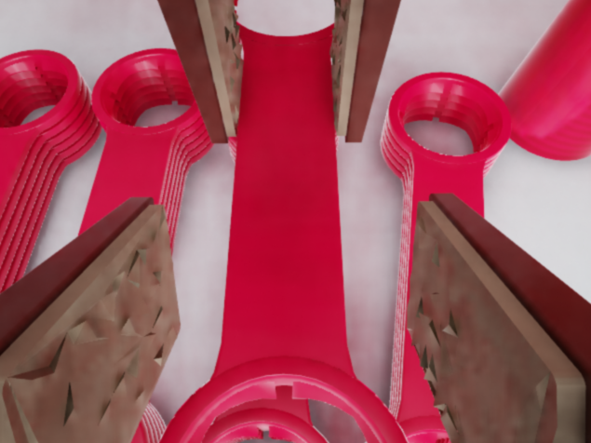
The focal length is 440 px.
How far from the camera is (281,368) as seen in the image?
70 mm

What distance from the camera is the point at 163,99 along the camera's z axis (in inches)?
6.79

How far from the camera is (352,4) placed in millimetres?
67

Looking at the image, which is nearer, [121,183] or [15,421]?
[15,421]

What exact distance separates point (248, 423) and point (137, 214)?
0.208 feet

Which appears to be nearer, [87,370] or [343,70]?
[87,370]

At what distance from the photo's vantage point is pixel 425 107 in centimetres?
16.3

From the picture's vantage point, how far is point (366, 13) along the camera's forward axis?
0.07 meters

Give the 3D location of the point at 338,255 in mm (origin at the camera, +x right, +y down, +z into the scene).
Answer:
(8, 6, 79)

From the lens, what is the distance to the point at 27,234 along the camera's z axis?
139 millimetres

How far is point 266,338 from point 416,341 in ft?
0.08

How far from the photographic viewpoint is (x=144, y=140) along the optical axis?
13.7 cm

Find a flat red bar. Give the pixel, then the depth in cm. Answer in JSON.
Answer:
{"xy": [276, 141], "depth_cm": 9.1}

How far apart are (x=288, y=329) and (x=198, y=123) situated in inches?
3.69

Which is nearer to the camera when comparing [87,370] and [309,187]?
[87,370]

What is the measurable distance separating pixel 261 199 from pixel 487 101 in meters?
0.10

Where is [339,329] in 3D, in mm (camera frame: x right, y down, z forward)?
(7, 18, 73)

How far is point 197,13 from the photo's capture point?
6.8 centimetres
